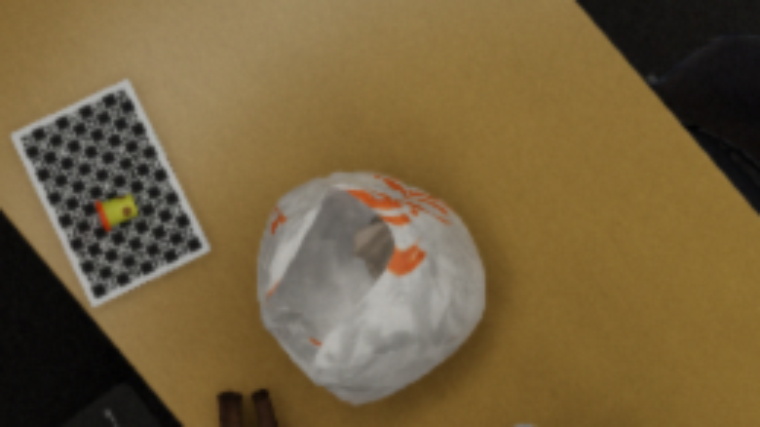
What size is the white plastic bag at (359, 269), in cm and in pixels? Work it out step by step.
True size ≈ 34.0 cm
Opposite edges: (293, 190), (438, 363)
Size in pixels = √((438 − 293)² + (363 − 190)²) = 226 px
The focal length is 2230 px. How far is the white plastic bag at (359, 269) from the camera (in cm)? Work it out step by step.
Depth = focal length × true size ÷ size in pixels = 2230 × 34.0 ÷ 226 = 335.5 cm
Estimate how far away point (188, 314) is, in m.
3.491
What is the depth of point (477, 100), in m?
3.567
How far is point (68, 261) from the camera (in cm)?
348.5
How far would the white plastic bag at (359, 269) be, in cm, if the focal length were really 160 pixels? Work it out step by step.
Depth = focal length × true size ÷ size in pixels = 160 × 34.0 ÷ 226 = 24.1 cm
